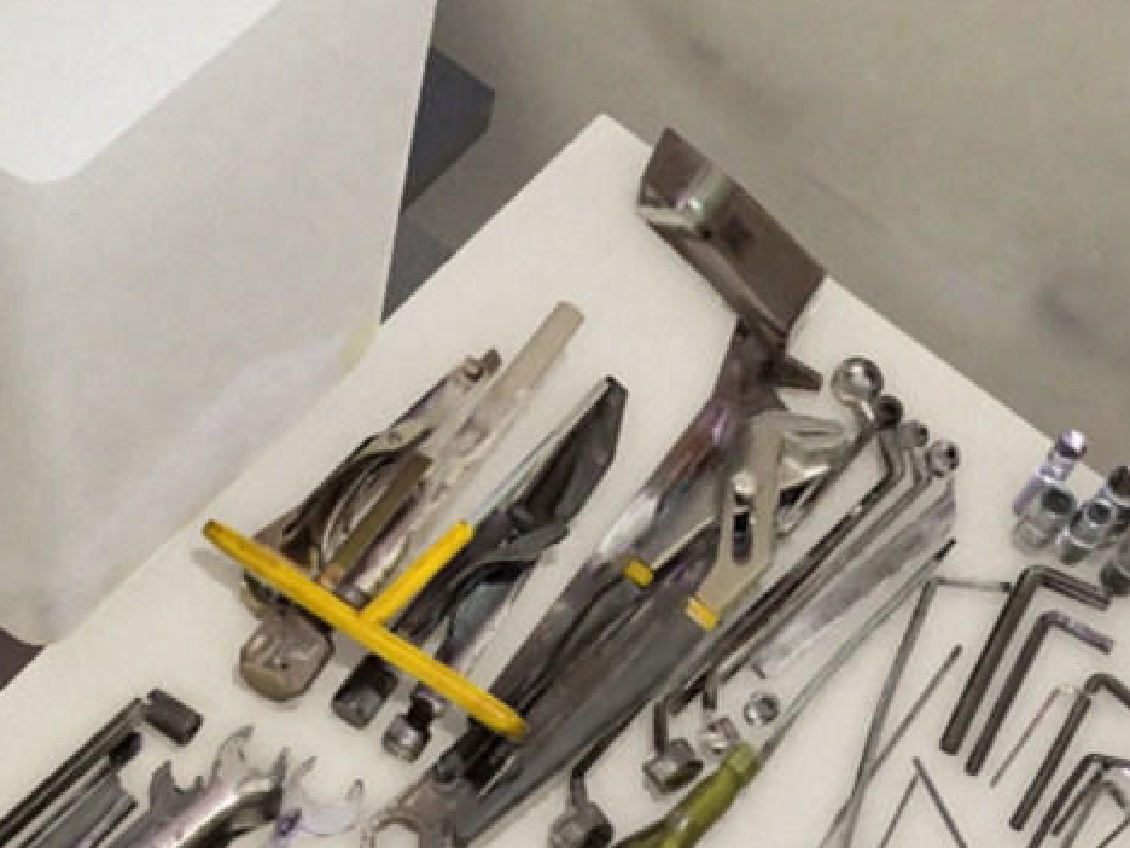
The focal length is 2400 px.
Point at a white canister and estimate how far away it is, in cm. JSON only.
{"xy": [148, 112], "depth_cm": 73.0}
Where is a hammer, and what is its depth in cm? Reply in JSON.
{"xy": [720, 225], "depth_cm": 110.2}
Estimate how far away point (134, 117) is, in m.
0.728
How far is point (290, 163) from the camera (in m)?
0.824
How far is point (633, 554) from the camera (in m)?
1.038
